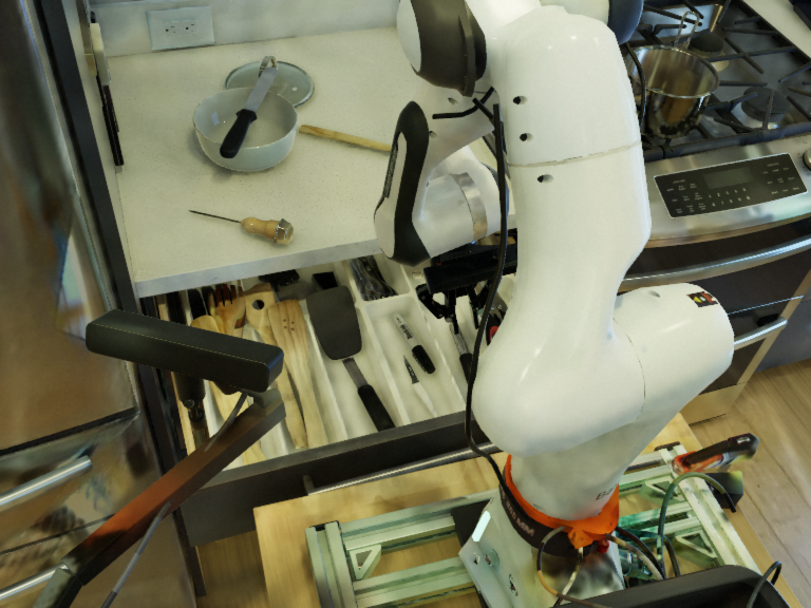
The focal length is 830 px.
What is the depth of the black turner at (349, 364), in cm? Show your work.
Actual size ≈ 21.0 cm
Endpoints: (325, 289), (363, 405)
Apparent size = √((363 - 325)² + (405 - 289)²) = 122 px
Depth = focal length × actual size / apparent size = 830 × 21.0 / 122 = 142.9 cm
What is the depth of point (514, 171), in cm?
67.8
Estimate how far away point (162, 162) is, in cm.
144.0
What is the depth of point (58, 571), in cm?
69.9
